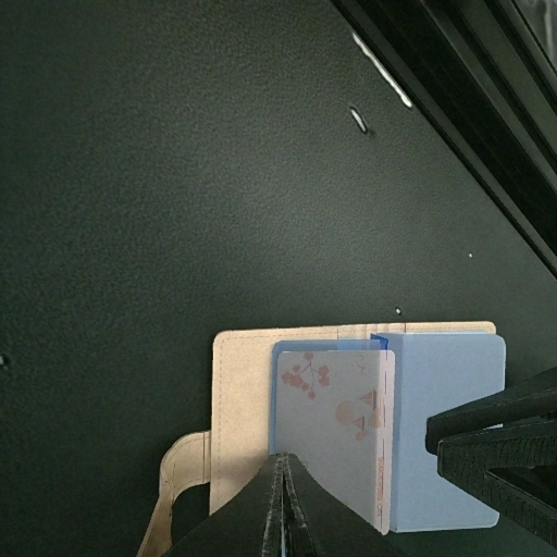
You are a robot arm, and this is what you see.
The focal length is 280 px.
distance from fingertips to the white patterned card at pixel (384, 469) in m? Tell me briefly. Answer: 0.048 meters.
Is the spot at pixel (511, 372) rightward of where the gripper currently is? Return a boolean. Answer: true
How far should you strafe to line up with the spot at pixel (444, 187) in m? Tell me briefly. Answer: Should be 0.092 meters to the right.
